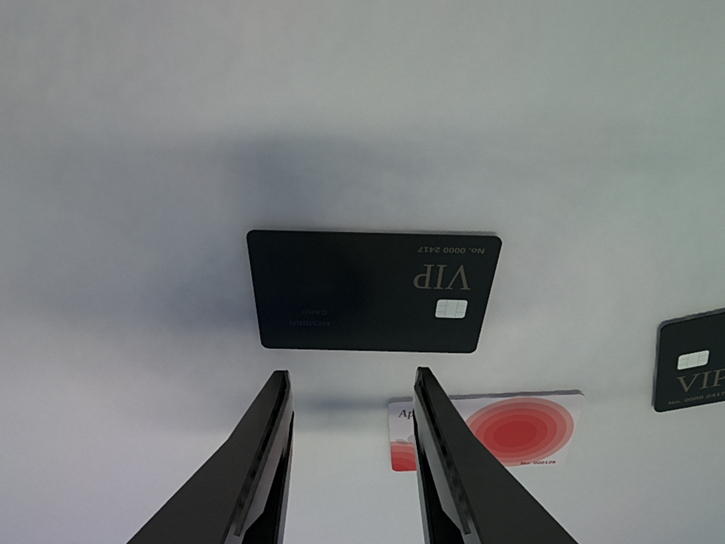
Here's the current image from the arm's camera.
Estimate the true distance between point (718, 500) and point (450, 324). -> about 208 millimetres
the depth at point (450, 324)? -> about 171 millimetres
Is point (718, 500) more than 500 millimetres from where the picture was taken? -> no
What distance separates point (565, 307) from the camera? -> about 169 millimetres
Is point (307, 465) or is point (410, 144) the farther one from the camera? -> point (307, 465)
What is the depth value of point (719, 208)? -> about 146 millimetres
What's the camera's distance to point (610, 282)? -> about 163 millimetres
